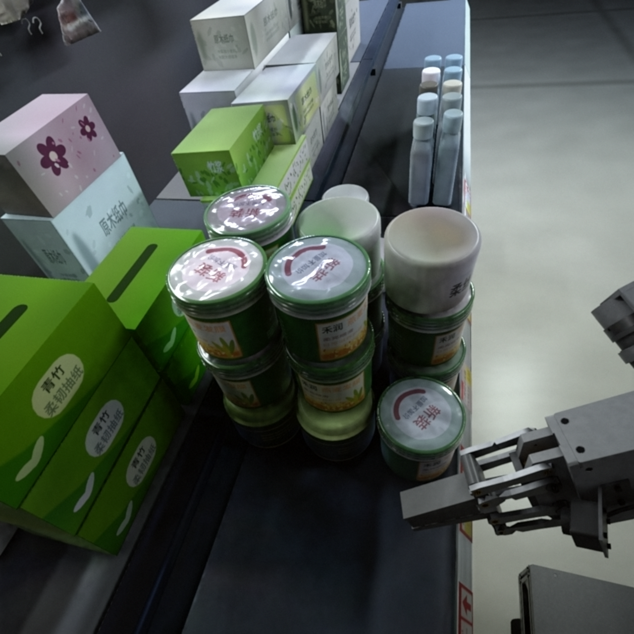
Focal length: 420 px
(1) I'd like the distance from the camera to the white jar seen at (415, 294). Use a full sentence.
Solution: Along the camera's viewing axis, the white jar seen at (415, 294) is 42.4 centimeters out.
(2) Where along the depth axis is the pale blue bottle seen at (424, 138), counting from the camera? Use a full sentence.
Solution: Judging by eye, the pale blue bottle seen at (424, 138) is 80.0 centimeters from the camera.
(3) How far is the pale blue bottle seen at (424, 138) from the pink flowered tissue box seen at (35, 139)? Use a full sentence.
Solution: distance from the pale blue bottle seen at (424, 138) to the pink flowered tissue box seen at (35, 139) is roughly 64.2 centimeters
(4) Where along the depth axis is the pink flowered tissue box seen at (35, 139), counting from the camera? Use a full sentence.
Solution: From the lens, the pink flowered tissue box seen at (35, 139) is about 57.8 centimeters away.
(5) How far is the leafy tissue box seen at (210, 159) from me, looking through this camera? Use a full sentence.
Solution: From where the picture was taken, the leafy tissue box seen at (210, 159) is about 71.7 centimeters away.
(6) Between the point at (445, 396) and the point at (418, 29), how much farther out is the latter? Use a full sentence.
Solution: With the point at (445, 396) set to zero depth, the point at (418, 29) sits at 124.0 centimeters.
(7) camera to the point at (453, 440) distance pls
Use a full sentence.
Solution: The point at (453, 440) has a depth from the camera of 44.7 centimeters.
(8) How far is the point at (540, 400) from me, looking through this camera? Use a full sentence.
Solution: The camera sees the point at (540, 400) at a depth of 190.8 centimeters.
